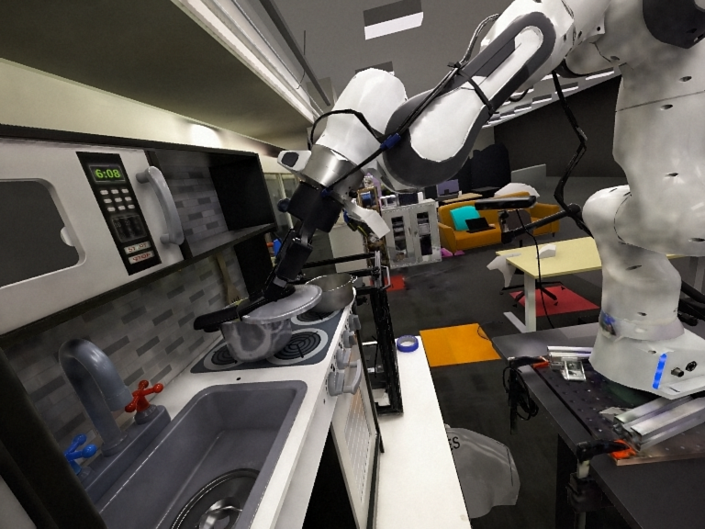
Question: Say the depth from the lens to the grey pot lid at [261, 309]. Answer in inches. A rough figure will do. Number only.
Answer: 17

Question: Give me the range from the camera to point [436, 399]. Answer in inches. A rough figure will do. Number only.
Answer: 40

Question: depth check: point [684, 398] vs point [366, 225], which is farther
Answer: point [684, 398]

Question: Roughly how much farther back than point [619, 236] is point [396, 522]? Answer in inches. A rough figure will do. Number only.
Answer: 6

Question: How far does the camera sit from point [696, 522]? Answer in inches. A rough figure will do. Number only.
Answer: 17

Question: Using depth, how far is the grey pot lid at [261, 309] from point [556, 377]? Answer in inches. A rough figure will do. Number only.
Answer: 29

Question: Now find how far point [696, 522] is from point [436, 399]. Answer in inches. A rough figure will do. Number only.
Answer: 25

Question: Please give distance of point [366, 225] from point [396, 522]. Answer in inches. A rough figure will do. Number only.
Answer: 29

